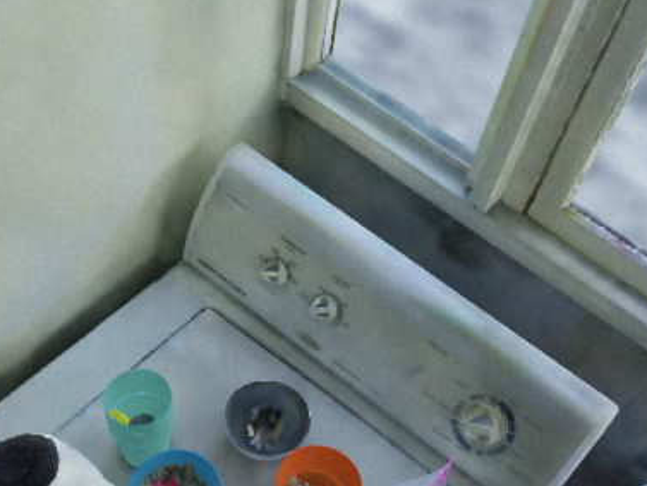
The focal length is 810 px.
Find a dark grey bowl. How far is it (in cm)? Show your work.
Location: (277, 423)
Edges: (223, 419), (310, 419)
Size in pixels = 310 - 223 = 87 px
True size ≈ 12.3 cm
Depth = focal length × true size / size in pixels = 810 × 12.3 / 87 = 114.5 cm
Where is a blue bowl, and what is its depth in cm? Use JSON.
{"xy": [146, 467], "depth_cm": 108.6}
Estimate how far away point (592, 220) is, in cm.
120.7
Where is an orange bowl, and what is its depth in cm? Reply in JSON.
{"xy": [342, 476], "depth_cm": 115.5}
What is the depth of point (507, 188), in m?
1.25
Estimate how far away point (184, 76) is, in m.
1.12
